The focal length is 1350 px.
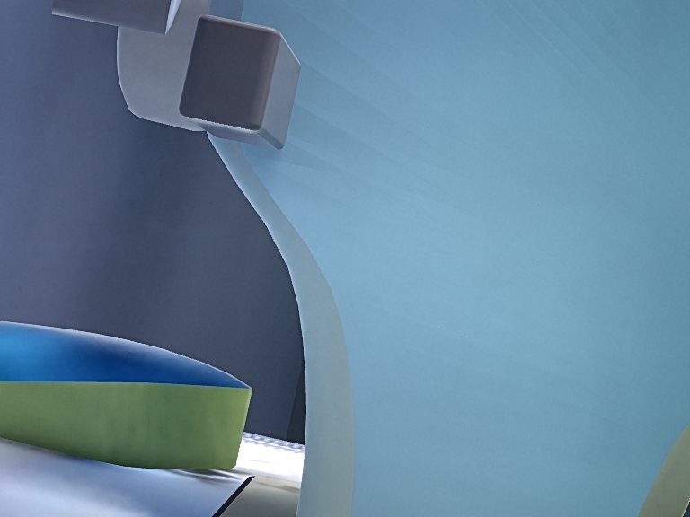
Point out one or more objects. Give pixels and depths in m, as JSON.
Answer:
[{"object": "blue green block", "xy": [85, 404], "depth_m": 0.533}]

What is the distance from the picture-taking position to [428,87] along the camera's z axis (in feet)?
1.448

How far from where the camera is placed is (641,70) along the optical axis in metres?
0.436

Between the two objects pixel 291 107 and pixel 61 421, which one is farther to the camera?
pixel 61 421

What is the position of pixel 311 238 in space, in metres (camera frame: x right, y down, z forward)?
(-0.011, -0.007, 0.443)

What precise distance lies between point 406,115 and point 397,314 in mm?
65

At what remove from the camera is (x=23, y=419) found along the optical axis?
0.537m

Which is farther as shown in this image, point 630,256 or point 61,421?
point 61,421

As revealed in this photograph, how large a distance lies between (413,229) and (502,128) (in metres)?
0.044

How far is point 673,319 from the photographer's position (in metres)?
0.435

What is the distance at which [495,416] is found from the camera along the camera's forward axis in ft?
1.442

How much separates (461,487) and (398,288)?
6.8cm

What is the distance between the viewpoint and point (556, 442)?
0.439 m

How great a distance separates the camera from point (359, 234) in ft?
1.452

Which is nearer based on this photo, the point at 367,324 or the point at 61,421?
the point at 367,324

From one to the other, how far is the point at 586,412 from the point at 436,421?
4.9 centimetres

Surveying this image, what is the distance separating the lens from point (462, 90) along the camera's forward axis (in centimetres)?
44.0

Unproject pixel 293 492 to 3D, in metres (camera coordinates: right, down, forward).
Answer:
(-0.021, 0.096, 0.550)
